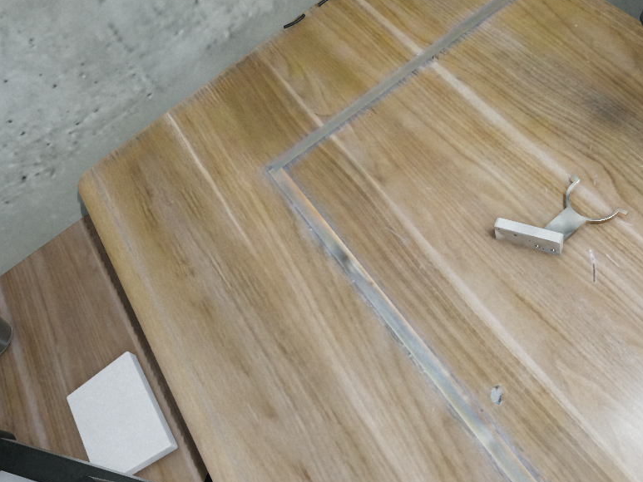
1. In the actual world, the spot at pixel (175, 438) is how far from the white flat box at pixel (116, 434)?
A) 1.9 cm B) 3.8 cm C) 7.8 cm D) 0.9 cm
C
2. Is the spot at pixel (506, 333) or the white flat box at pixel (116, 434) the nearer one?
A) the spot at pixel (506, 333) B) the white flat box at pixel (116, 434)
A
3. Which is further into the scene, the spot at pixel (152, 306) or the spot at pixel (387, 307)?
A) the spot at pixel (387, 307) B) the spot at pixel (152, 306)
B
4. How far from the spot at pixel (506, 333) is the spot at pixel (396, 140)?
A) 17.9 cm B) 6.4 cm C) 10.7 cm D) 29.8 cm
D
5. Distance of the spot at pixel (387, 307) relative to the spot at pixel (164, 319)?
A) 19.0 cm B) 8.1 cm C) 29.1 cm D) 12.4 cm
C
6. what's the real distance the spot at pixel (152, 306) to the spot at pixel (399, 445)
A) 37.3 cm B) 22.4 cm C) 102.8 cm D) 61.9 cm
A
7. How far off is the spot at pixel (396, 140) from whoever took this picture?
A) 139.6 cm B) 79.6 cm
B
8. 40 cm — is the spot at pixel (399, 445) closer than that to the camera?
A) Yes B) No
B
